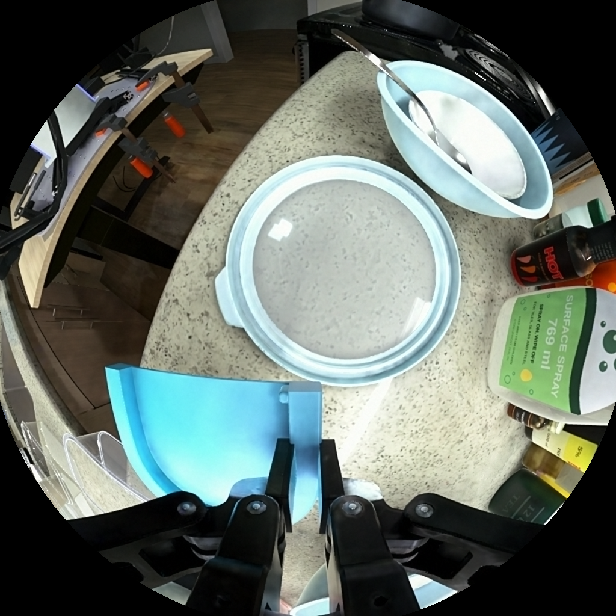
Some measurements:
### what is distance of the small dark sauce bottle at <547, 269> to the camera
~115 millimeters

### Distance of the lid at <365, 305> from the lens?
~166 millimeters

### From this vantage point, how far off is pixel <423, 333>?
~158 millimeters

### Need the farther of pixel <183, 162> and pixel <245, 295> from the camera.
Pixel <183, 162>

